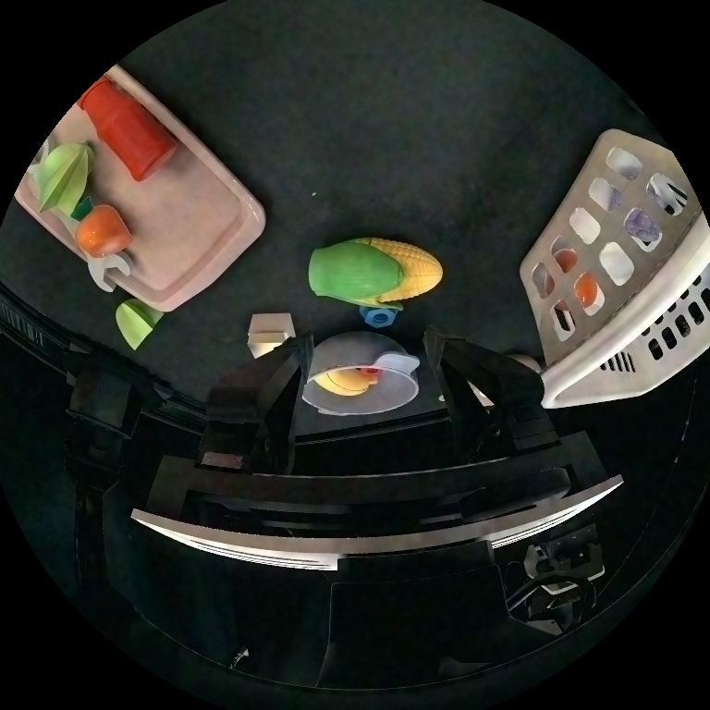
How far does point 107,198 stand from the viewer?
0.311 ft

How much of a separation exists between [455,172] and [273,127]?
0.103 metres

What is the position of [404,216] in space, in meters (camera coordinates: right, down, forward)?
(0.031, -0.087, 0.146)

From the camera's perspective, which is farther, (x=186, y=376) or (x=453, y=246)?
(x=186, y=376)

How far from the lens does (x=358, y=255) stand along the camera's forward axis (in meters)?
0.134

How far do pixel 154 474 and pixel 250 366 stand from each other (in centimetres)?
60.1

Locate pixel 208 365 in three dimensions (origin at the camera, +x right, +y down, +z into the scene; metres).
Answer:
(-0.188, 0.014, 0.296)

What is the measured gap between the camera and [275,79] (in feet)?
0.225

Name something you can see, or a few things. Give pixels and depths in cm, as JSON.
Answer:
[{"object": "white basket", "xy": [635, 278], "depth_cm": 6.6}]

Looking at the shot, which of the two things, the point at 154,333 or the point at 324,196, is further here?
the point at 154,333

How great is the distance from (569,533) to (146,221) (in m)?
0.366

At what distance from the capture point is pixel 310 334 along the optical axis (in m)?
0.140

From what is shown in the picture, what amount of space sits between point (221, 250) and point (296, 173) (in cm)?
6.9

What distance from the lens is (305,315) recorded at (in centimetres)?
22.6

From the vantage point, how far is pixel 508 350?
29.0 cm

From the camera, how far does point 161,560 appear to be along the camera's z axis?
1.089 feet

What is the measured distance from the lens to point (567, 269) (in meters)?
0.137

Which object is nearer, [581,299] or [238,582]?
[581,299]
